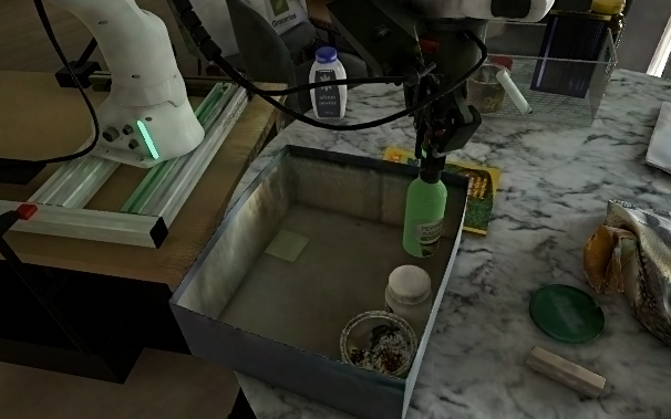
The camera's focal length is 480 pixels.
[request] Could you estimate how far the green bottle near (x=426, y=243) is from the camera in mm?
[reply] 621 mm
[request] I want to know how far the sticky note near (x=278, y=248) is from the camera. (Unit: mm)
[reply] 706 mm
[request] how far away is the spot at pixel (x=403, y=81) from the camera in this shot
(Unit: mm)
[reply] 362 mm
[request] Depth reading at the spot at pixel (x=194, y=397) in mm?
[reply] 1326 mm
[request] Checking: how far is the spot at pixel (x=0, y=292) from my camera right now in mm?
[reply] 1327 mm
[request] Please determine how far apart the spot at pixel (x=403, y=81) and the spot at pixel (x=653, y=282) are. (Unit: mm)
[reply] 403 mm
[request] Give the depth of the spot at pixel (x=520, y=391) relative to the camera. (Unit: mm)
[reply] 529 mm
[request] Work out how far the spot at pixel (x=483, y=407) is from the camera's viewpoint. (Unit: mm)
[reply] 518 mm
